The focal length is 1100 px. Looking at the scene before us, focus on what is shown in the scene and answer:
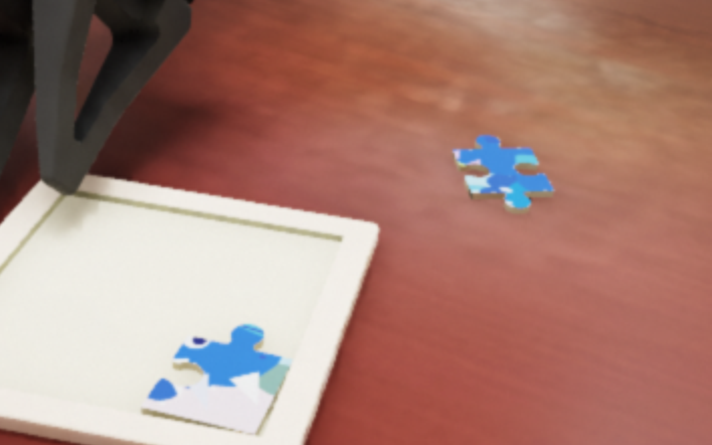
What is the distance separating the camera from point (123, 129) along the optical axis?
15.56 inches

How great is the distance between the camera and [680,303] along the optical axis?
328 millimetres

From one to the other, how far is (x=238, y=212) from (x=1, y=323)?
3.15 inches

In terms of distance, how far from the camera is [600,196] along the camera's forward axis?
1.239ft

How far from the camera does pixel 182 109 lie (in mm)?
410

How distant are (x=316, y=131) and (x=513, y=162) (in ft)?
0.239

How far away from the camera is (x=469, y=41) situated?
47.9 centimetres

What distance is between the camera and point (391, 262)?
0.337 meters

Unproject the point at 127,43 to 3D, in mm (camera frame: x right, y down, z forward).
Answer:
(-73, -57, 358)

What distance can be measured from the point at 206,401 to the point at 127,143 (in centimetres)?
14.1

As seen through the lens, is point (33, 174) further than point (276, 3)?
No

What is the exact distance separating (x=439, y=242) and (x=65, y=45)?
0.126m

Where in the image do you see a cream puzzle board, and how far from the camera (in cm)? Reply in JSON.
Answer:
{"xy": [91, 307], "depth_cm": 30.6}

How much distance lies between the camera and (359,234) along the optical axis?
338 mm

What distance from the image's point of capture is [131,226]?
0.339 meters

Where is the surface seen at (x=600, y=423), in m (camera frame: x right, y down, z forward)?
(0.064, 0.052, 0.282)
